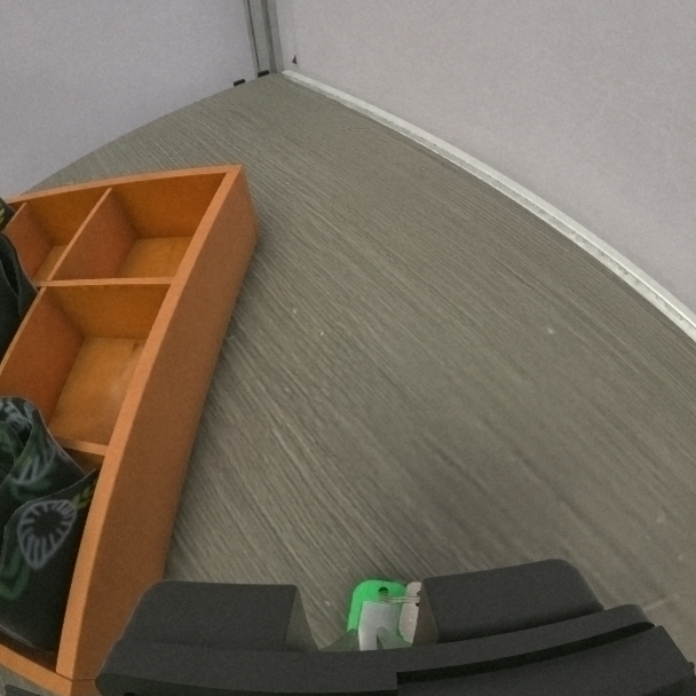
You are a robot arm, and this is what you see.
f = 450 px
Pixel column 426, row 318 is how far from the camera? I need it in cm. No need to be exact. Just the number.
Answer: 23
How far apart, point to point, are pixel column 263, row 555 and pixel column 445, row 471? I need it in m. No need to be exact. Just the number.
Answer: 0.08
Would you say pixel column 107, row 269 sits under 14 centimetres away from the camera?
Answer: no
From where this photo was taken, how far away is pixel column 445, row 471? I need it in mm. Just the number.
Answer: 180
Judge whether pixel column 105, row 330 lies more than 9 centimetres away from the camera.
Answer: yes
